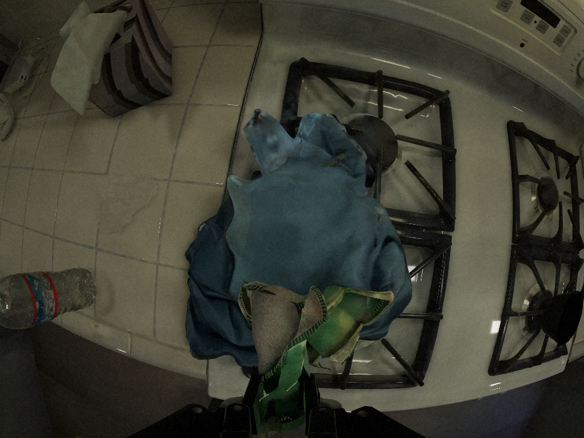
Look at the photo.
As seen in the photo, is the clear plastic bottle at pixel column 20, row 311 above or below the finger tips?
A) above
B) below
A

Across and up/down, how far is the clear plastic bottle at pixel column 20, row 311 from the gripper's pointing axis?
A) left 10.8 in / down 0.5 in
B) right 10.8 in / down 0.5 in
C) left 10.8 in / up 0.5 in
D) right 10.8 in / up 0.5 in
C

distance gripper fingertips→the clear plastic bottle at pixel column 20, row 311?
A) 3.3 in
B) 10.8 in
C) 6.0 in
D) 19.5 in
B

